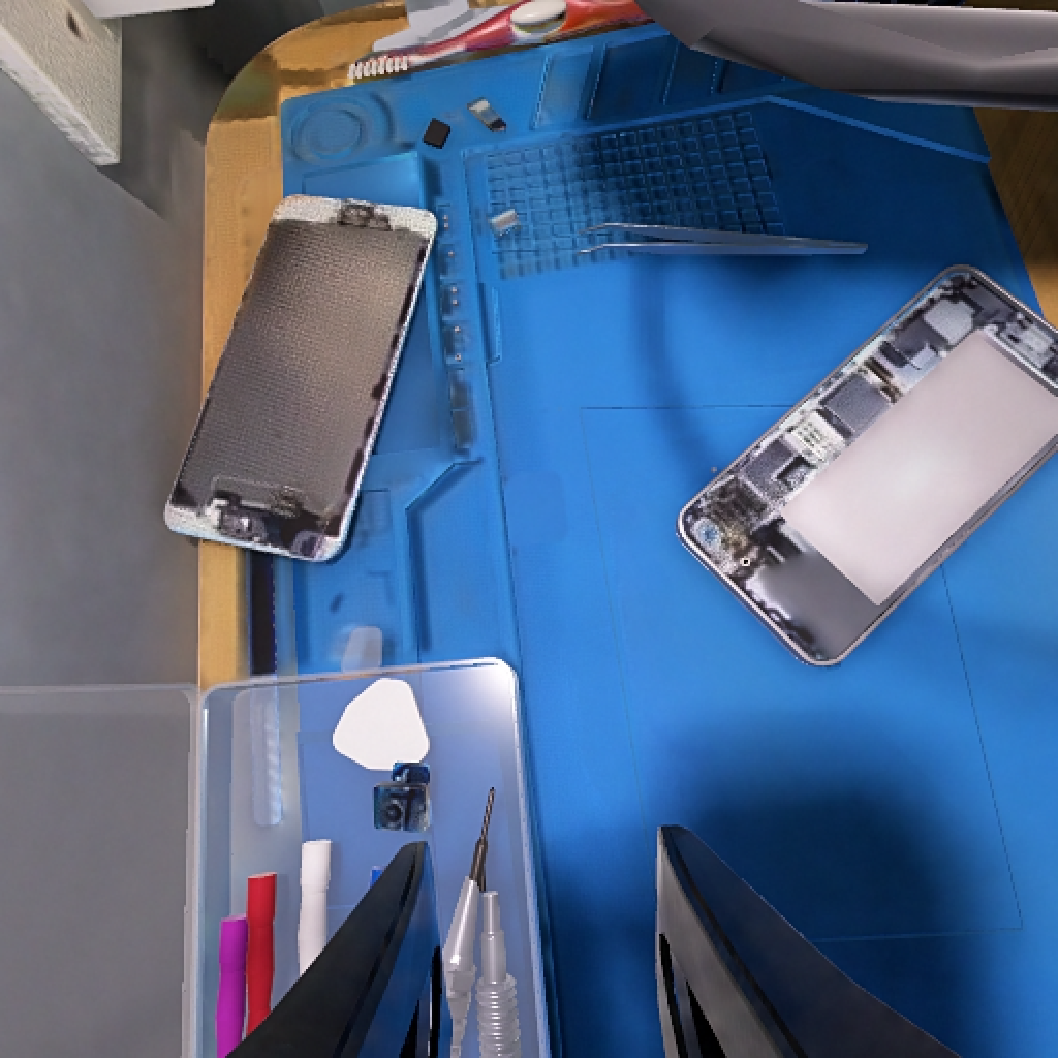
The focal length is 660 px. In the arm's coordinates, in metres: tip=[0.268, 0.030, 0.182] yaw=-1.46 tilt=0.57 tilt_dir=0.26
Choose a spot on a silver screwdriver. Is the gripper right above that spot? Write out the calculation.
Silver screwdriver: pixel (459, 951)
Where the gripper would land: (567, 766)
Error right in the picture ~ -0.035 m
Error up in the picture ~ -0.047 m
Picture right, in the arm's axes = (cos(yaw), sin(yaw)) = (cos(-1.46), sin(-1.46)) = (0.111, -0.994)
Picture up, in the arm's axes = (-sin(yaw), cos(yaw)) = (0.994, 0.111)
Move = error right * picture right + error up * picture up = -0.035 * (0.111, -0.994) + (-0.047) * (0.994, 0.111) = (-0.051, 0.030) m
Target = tip + move = (0.268, 0.030) + (-0.051, 0.030) = (0.217, 0.060) m
Length of the move = sqrt((-0.051)**2 + 0.030**2) = 0.059 m
Lined up (within 0.02 m)? 0.059 >= 0.02, so no
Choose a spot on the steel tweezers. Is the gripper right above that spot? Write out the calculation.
Steel tweezers: pixel (790, 244)
Where the gripper would land: (567, 766)
Error right in the picture ~ 0.101 m
Error up in the picture ~ 0.186 m
Picture right, in the arm's axes = (cos(yaw), sin(yaw)) = (cos(-1.46), sin(-1.46)) = (0.111, -0.994)
Picture up, in the arm's axes = (-sin(yaw), cos(yaw)) = (0.994, 0.111)
Move = error right * picture right + error up * picture up = 0.101 * (0.111, -0.994) + 0.186 * (0.994, 0.111) = (0.196, -0.080) m
Target = tip + move = (0.268, 0.030) + (0.196, -0.080) = (0.464, -0.050) m
Length of the move = sqrt(0.196**2 + (-0.080)**2) = 0.212 m
Lined up (within 0.02 m)? 0.212 >= 0.02, so no
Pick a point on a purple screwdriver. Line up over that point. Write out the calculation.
Purple screwdriver: pixel (236, 949)
Where the gripper would land: (567, 766)
Error right in the picture ~ -0.106 m
Error up in the picture ~ -0.045 m
Picture right, in the arm's axes = (cos(yaw), sin(yaw)) = (cos(-1.46), sin(-1.46)) = (0.111, -0.994)
Picture up, in the arm's axes = (-sin(yaw), cos(yaw)) = (0.994, 0.111)
Move = error right * picture right + error up * picture up = -0.106 * (0.111, -0.994) + (-0.045) * (0.994, 0.111) = (-0.056, 0.100) m
Target = tip + move = (0.268, 0.030) + (-0.056, 0.100) = (0.212, 0.130) m
Length of the move = sqrt((-0.056)**2 + 0.100**2) = 0.115 m
Lined up already (within 0.02 m)? 0.115 >= 0.02, so no
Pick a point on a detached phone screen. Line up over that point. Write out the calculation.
Detached phone screen: pixel (337, 335)
Where the gripper would land: (567, 766)
Error right in the picture ~ -0.078 m
Error up in the picture ~ 0.168 m
Picture right, in the arm's axes = (cos(yaw), sin(yaw)) = (cos(-1.46), sin(-1.46)) = (0.111, -0.994)
Picture up, in the arm's axes = (-sin(yaw), cos(yaw)) = (0.994, 0.111)
Move = error right * picture right + error up * picture up = -0.078 * (0.111, -0.994) + 0.168 * (0.994, 0.111) = (0.158, 0.096) m
Target = tip + move = (0.268, 0.030) + (0.158, 0.096) = (0.426, 0.126) m
Length of the move = sqrt(0.158**2 + 0.096**2) = 0.185 m
Lined up already (within 0.02 m)? 0.185 >= 0.02, so no
